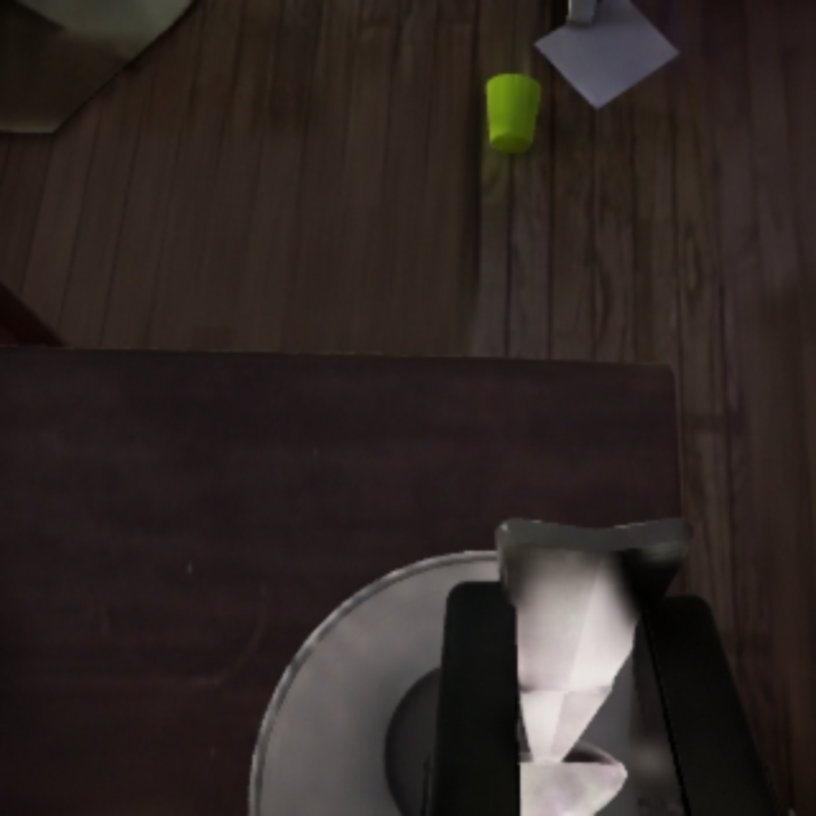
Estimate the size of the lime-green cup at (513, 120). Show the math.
Physical size ≈ 10.1 cm
Edge pixels: (513, 74), (513, 152)
Size in pixels = 152 − 74 = 78 px
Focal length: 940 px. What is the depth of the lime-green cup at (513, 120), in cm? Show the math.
Distance = focal length × physical size ÷ size in pixels = 940 × 10.1 ÷ 78 = 121.7 cm
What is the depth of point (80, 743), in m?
0.363
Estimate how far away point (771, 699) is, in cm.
110.9
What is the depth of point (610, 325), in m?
1.246
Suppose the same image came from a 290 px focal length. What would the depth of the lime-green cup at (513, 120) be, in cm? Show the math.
Distance = focal length × physical size ÷ size in pixels = 290 × 10.1 ÷ 78 = 37.6 cm
